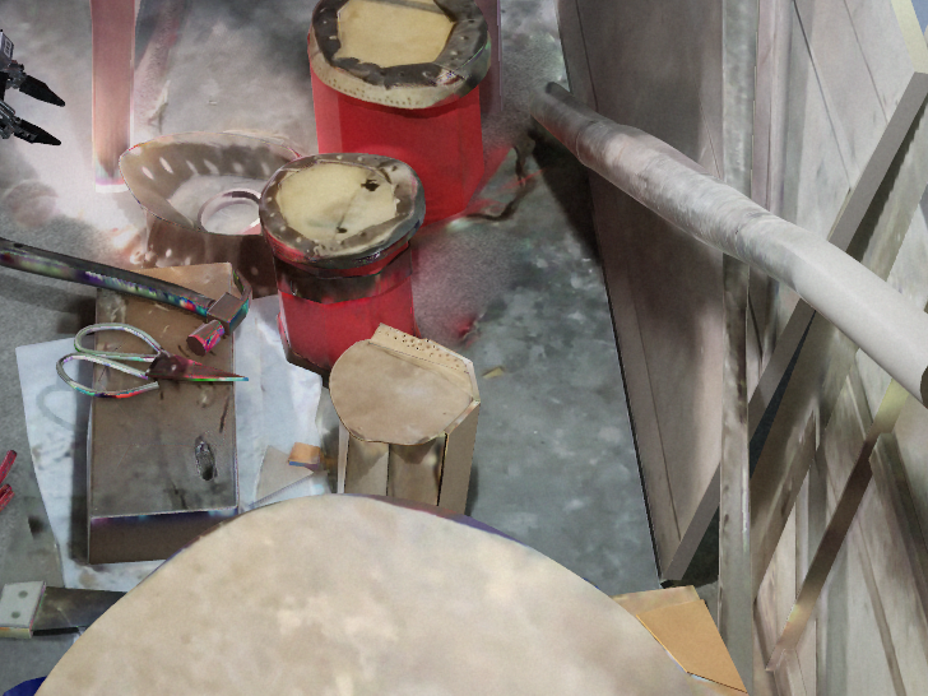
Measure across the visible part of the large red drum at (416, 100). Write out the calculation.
Physical size: about 21.5 cm
Edge pixels: (313, 100), (478, 100)
Apparent size = 478 - 313 = 165 px
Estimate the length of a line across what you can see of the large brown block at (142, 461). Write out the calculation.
Physical size: about 17.5 cm
Edge pixels: (86, 463), (238, 460)
Apparent size = sqrt((238 - 86)^2 + (463 - 460)^2) = 152 px
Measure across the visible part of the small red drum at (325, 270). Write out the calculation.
Physical size: about 16.7 cm
Edge pixels: (275, 270), (412, 270)
Apparent size = 412 - 275 = 137 px
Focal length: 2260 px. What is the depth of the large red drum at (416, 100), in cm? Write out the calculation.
Distance from the camera = focal length * physical size / apparent size = 2260 * 21.5 / 165 = 294.5 cm
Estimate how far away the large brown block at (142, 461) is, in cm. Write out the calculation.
Distance from the camera = focal length * physical size / apparent size = 2260 * 17.5 / 152 = 260.2 cm
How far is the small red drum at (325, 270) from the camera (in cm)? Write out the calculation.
Distance from the camera = focal length * physical size / apparent size = 2260 * 16.7 / 137 = 275.5 cm
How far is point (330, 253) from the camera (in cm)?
265.1
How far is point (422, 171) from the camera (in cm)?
293.9
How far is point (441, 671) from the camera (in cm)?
183.6
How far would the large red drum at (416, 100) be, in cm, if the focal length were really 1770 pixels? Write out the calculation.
Distance from the camera = focal length * physical size / apparent size = 1770 * 21.5 / 165 = 230.6 cm
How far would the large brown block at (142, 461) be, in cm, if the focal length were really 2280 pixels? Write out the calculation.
Distance from the camera = focal length * physical size / apparent size = 2280 * 17.5 / 152 = 262.5 cm
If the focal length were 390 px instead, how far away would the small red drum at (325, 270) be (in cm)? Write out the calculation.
Distance from the camera = focal length * physical size / apparent size = 390 * 16.7 / 137 = 47.5 cm
